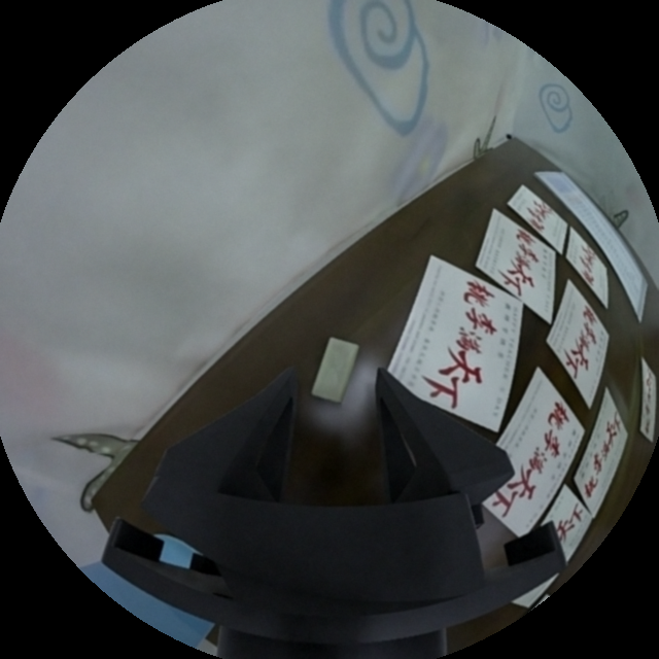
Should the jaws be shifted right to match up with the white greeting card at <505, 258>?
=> Yes.
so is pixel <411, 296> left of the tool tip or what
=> No.
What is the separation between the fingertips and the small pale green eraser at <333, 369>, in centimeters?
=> The fingertips are 1.9 cm from the small pale green eraser at <333, 369>.
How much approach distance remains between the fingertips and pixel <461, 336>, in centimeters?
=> 3.7 cm from the fingertips.
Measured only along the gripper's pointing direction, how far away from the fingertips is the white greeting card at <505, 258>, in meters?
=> Roughly 0.096 m.
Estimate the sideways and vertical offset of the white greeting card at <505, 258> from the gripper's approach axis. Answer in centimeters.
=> Aligning the claw with the white greeting card at <505, 258> in the end effector's frame takes 15.5 cm right and 4.8 cm up.
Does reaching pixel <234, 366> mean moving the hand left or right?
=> Hmm, left.
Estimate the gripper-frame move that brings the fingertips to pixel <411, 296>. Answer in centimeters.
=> In the gripper frame, the offset from the fingertips to pixel <411, 296> is 5.3 cm right, 1.8 cm up and 6.3 cm forward.
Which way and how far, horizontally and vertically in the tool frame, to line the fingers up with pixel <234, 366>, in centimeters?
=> The sideways and vertical offset from the gripper's axis to pixel <234, 366> is 6.6 cm left and 1.5 cm down.
